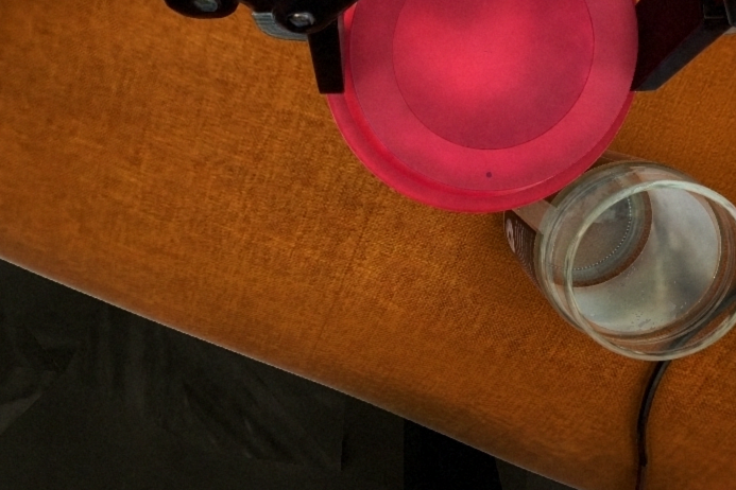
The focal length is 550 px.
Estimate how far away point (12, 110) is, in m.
0.346
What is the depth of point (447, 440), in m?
0.547
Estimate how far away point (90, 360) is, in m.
0.880
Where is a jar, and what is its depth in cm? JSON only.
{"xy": [671, 287], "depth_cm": 28.0}
